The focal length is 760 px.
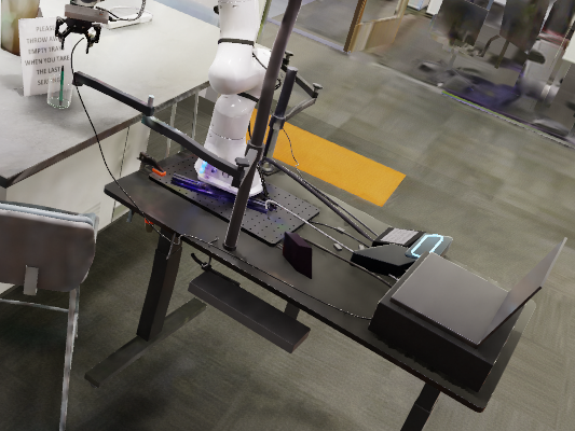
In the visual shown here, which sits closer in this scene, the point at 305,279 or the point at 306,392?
the point at 305,279

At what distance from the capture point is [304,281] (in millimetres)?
2053

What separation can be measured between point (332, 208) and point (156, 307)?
0.710m

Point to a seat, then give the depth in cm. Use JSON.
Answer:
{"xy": [56, 248], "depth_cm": 220.8}

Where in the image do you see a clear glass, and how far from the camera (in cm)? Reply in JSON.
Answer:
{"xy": [60, 100], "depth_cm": 254.0}

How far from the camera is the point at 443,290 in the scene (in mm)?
1996

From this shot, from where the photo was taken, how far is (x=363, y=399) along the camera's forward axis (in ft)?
10.564

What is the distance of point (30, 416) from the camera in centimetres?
266.4

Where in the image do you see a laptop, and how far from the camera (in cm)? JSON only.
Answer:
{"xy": [462, 319], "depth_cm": 190.4}

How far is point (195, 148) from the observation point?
1773mm

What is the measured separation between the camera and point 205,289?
2108mm

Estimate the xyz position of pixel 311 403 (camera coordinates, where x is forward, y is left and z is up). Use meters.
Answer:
(3.111, -0.097, -0.771)

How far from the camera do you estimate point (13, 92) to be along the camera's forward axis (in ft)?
8.410

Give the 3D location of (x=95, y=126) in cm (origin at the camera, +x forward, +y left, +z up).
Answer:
(251.8, 64.0, 29.7)

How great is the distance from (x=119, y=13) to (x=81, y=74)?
68.01 inches

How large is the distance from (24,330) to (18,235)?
3.234 feet

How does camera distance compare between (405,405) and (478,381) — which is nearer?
(478,381)

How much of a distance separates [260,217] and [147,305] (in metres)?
0.620

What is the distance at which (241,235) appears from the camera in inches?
85.08

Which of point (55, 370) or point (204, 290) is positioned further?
point (55, 370)
